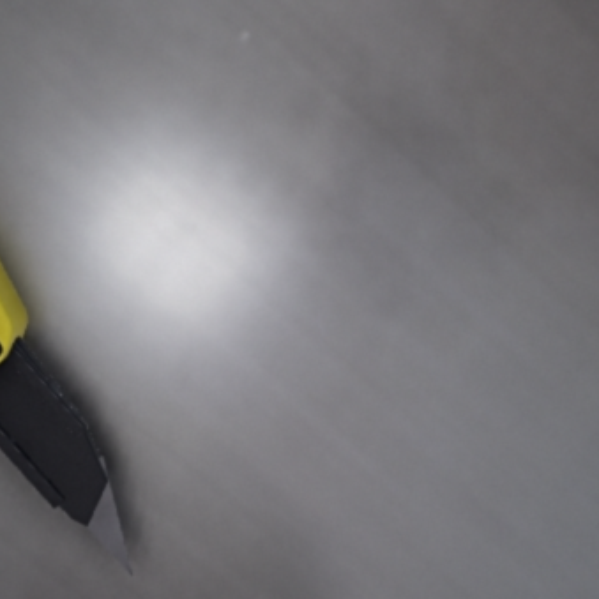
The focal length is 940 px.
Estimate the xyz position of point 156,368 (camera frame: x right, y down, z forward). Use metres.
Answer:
(-0.036, 0.018, 0.237)

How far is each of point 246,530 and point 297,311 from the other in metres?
0.06

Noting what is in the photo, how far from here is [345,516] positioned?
24.4 centimetres

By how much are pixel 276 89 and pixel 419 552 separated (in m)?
0.12

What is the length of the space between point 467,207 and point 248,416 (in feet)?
0.25

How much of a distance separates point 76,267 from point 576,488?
0.459ft

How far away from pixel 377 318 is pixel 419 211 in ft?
0.09

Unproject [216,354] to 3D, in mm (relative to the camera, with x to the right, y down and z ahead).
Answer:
(-21, 14, 236)

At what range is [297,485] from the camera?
243mm

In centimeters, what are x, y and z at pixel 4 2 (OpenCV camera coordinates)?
(-6.8, -6.9, 22.2)

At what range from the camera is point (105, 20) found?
222mm

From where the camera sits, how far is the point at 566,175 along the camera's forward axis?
0.747ft

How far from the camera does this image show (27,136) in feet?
0.74

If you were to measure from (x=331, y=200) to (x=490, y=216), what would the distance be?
0.127ft

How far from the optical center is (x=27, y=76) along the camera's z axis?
22.5 cm

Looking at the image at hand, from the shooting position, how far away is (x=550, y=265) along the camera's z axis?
0.760 ft

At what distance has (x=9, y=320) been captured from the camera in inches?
8.70

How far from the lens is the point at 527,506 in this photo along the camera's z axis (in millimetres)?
243
